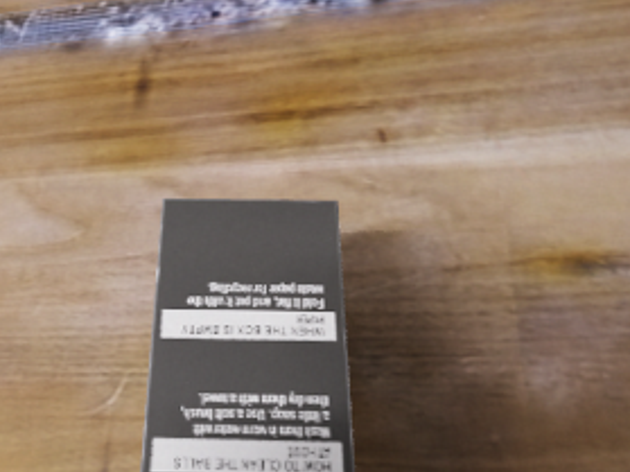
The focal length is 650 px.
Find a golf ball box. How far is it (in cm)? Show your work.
Location: (260, 296)
Endpoints: (142, 455), (353, 455)
Size in the image = 353 - 142 = 211 px
Real size: about 4.3 cm
Depth = focal length * real size / size in the image = 650 * 4.3 / 211 = 13.2 cm
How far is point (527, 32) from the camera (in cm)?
24.3
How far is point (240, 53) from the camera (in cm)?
26.9
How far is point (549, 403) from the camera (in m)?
0.196
